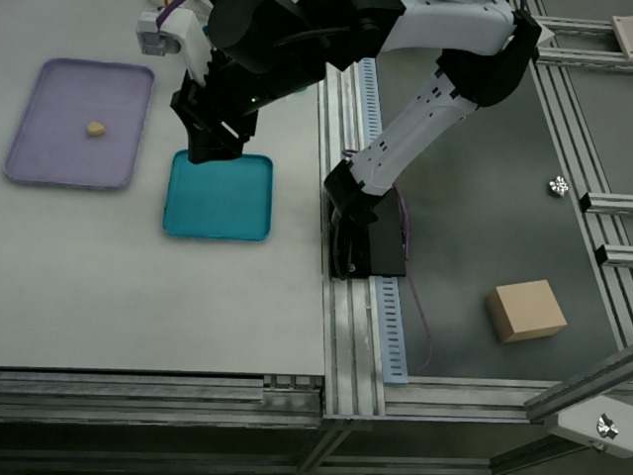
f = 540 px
lens-to-beige box at 511,314 distance: 85.2 centimetres
lens-to-teal tray at 229,198 distance: 95.4 centimetres
front-most of the surface at 123,316, the surface at 423,179: The surface at 123,316
